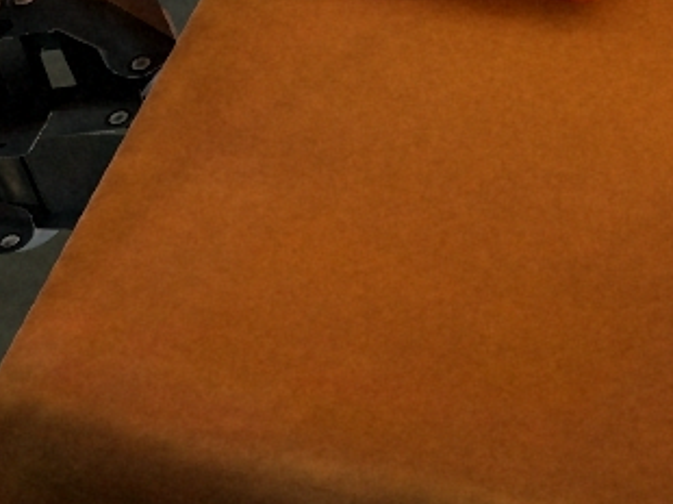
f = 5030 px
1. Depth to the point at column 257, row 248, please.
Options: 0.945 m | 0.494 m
0.945 m
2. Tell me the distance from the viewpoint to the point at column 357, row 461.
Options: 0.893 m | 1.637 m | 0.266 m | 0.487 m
0.893 m
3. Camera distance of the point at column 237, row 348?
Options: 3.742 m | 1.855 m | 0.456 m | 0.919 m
0.919 m
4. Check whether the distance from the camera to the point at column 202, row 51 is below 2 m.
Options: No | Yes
Yes
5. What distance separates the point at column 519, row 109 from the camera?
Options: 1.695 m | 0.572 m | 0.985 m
0.985 m
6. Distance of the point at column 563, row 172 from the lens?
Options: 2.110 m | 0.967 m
0.967 m
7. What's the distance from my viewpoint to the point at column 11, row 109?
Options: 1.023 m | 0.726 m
1.023 m
